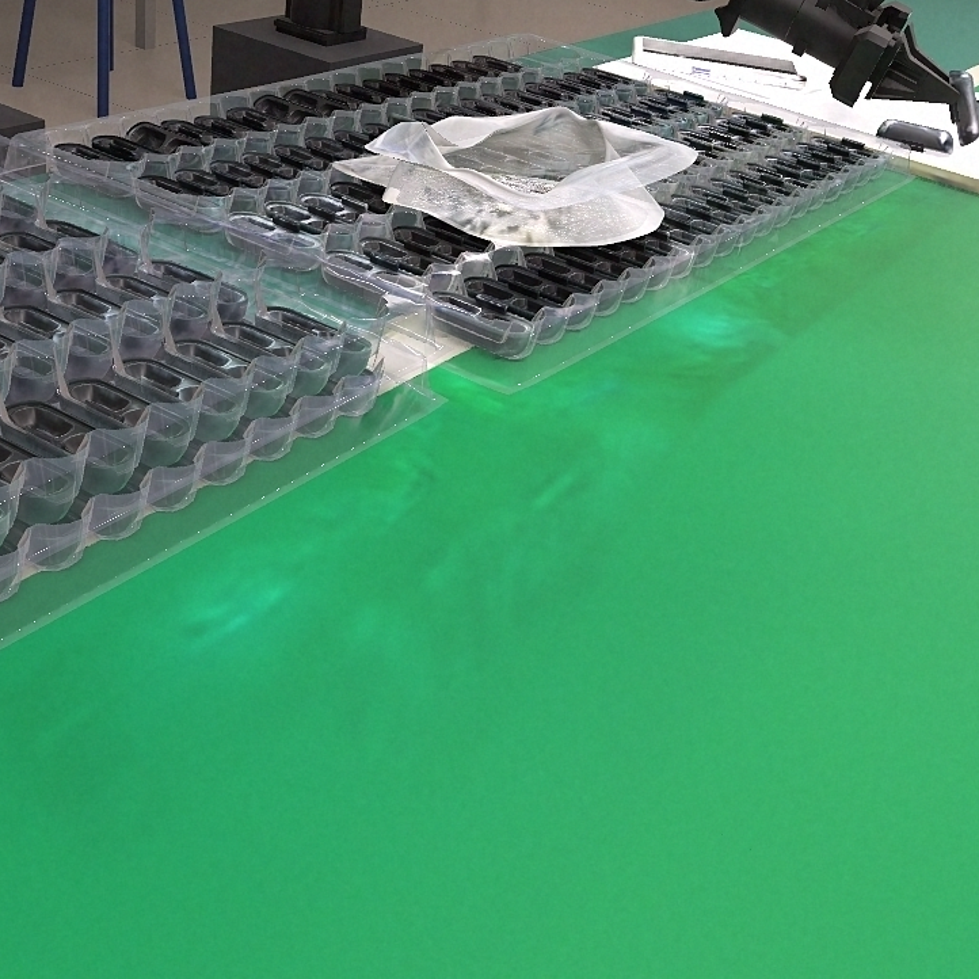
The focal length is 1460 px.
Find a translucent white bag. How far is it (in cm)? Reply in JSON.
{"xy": [453, 156], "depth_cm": 97.4}
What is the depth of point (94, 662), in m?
0.52
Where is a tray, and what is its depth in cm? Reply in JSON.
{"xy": [67, 488], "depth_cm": 52.9}
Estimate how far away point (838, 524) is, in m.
0.69
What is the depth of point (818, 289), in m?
0.96
